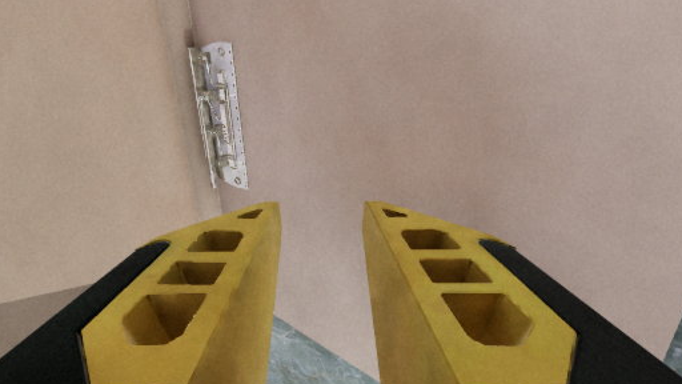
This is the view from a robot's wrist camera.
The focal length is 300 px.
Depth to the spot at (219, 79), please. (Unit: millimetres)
173 mm
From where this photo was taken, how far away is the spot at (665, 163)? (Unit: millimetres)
98 mm
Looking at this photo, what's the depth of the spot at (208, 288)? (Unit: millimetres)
51 mm
